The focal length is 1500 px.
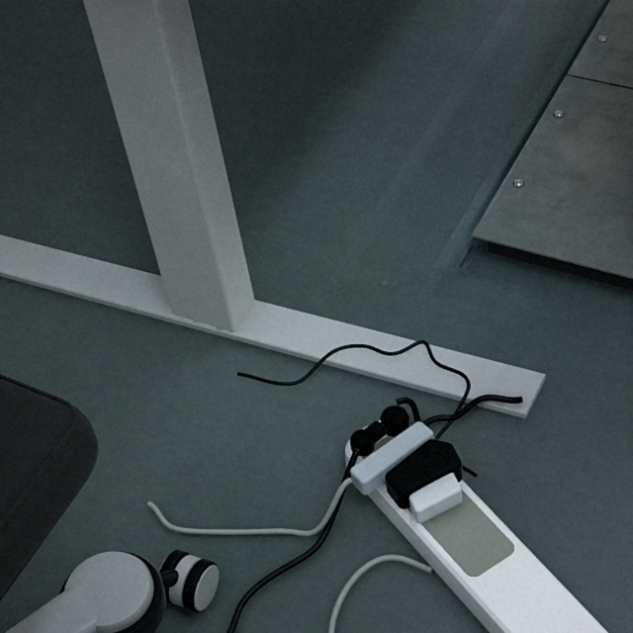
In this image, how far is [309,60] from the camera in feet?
6.669

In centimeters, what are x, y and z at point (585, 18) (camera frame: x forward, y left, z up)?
(202.0, -36.1, 40.1)

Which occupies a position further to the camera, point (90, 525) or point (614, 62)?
point (614, 62)

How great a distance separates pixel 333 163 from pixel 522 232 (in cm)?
30.2

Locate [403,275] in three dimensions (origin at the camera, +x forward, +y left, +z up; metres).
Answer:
(1.741, -0.100, 0.048)

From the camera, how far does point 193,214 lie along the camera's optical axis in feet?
5.129

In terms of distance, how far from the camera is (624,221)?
66.41 inches

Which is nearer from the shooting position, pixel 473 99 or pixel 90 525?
pixel 90 525

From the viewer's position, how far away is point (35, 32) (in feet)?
7.068

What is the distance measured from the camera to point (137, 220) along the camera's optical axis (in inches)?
73.22

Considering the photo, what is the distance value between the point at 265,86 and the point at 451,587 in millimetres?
824

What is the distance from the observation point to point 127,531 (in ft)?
5.063

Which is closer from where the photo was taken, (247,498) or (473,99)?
(247,498)

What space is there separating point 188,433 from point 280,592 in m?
0.232

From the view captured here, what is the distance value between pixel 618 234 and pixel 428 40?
1.616 feet

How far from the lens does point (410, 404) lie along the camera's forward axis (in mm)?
1553

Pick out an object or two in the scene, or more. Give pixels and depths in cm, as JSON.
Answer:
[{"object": "power strip", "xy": [473, 569], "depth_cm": 142.2}]

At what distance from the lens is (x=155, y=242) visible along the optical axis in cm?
163.3
